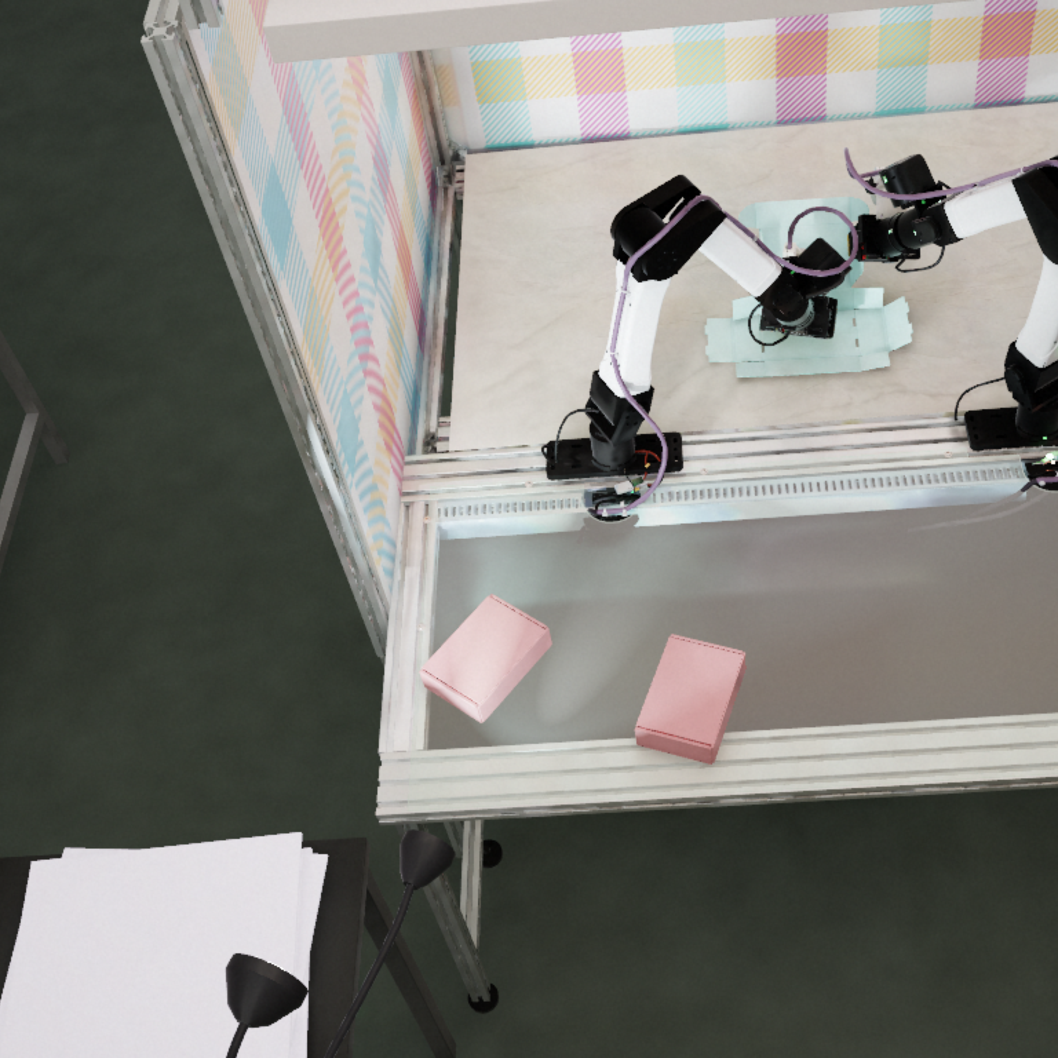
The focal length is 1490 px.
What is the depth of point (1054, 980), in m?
2.44
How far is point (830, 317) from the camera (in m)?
2.24
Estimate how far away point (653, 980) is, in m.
2.50
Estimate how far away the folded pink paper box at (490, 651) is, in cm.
197.4
